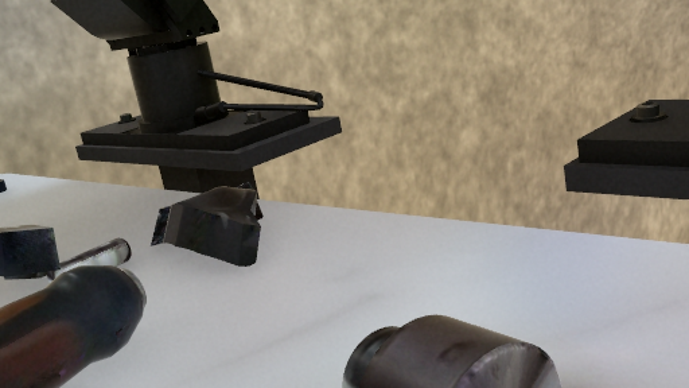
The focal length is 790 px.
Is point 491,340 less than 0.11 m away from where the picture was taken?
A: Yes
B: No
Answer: B: No
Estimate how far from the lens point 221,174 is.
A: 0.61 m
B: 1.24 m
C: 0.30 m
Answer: A: 0.61 m
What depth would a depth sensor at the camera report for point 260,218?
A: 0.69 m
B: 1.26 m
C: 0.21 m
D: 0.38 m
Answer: D: 0.38 m
